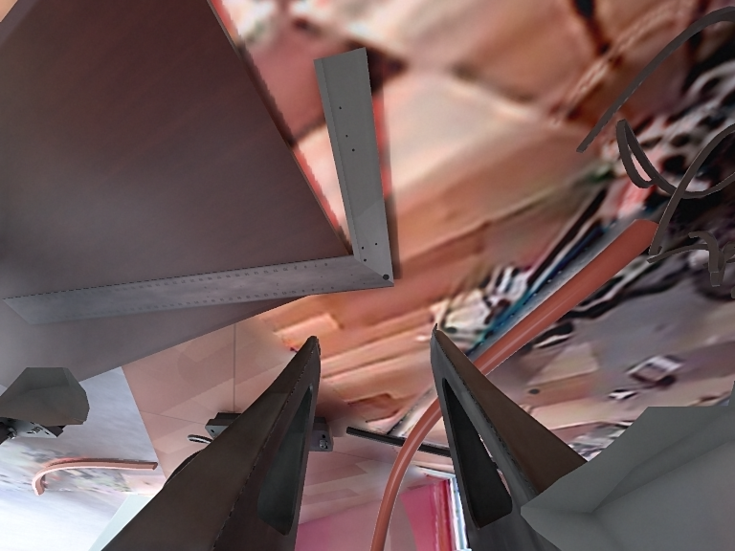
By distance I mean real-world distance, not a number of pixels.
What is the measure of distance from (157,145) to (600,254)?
1.171 feet

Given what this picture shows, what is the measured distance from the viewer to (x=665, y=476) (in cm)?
1.0

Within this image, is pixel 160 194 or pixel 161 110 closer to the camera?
pixel 161 110

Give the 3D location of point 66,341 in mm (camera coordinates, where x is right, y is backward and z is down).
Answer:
(-387, -283, 86)

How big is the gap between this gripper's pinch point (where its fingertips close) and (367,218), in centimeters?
10.9

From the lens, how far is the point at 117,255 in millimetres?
214

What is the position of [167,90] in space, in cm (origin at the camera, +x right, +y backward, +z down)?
(-13.3, -14.7, -12.4)

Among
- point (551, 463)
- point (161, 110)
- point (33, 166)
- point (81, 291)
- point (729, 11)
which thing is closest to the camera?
point (551, 463)

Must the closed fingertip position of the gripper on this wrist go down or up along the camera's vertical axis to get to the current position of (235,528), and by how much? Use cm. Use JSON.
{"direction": "down", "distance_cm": 1.6}

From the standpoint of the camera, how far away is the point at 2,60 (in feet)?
0.472

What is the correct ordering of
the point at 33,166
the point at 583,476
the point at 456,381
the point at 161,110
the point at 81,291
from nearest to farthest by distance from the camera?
the point at 583,476 → the point at 456,381 → the point at 161,110 → the point at 33,166 → the point at 81,291

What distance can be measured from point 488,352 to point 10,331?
1.924ft

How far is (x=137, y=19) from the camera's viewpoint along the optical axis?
0.131 meters

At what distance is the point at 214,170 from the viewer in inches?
6.71

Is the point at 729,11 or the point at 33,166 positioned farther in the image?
the point at 33,166

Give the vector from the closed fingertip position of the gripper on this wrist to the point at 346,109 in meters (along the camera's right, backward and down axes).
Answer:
(-0.017, -0.041, -0.140)

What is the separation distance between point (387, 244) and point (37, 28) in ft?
0.847

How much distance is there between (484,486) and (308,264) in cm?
18.1

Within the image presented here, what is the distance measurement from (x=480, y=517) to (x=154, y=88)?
0.919 ft

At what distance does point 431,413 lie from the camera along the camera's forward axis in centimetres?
28.8

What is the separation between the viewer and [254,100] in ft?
0.483

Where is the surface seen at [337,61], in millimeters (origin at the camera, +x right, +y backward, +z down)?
(-18, -133, -130)

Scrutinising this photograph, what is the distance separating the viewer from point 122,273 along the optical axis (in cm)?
22.4

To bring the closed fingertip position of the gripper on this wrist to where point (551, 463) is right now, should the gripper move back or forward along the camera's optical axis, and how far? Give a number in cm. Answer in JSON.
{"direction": "back", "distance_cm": 5.8}

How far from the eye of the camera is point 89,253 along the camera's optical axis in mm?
215

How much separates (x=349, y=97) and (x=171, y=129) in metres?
0.131

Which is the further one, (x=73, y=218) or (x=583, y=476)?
(x=73, y=218)
